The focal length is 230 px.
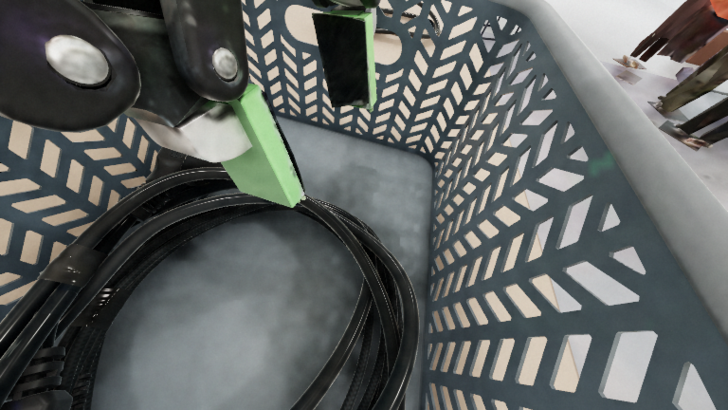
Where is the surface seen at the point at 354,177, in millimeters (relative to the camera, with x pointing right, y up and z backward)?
(-9, 24, -199)

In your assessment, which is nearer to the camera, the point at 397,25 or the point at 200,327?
the point at 200,327

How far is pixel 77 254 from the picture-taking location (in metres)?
0.10

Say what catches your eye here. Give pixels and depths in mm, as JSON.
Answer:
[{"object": "grey plastic basket", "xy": [677, 209], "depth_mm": 47}, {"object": "black coiled cable", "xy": [67, 292], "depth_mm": 92}]

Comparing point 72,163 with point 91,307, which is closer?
point 91,307

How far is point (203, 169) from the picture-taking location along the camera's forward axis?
125mm

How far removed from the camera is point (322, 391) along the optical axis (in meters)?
0.09

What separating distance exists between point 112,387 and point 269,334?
0.07 meters

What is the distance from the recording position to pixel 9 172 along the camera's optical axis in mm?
95

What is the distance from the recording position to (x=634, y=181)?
0.06 metres

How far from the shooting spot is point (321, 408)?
0.11 m

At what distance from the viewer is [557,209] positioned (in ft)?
0.24

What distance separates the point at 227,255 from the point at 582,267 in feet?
5.72

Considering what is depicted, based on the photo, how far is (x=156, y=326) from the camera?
0.401 ft

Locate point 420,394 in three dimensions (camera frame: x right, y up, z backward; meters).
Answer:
(0.030, -0.102, -0.123)

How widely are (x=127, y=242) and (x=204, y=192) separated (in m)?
0.04

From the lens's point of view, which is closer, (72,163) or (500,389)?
(500,389)

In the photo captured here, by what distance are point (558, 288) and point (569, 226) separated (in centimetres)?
47.1
